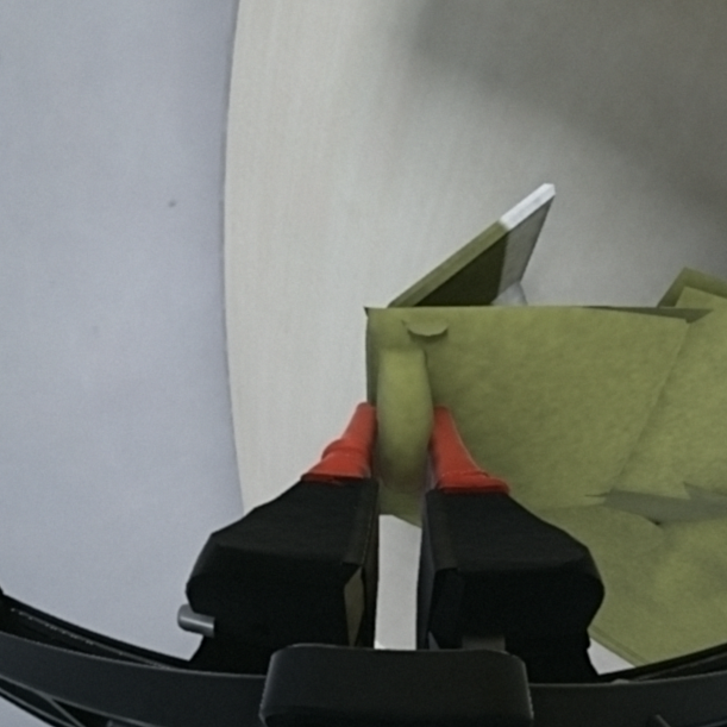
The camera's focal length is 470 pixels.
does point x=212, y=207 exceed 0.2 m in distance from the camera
yes

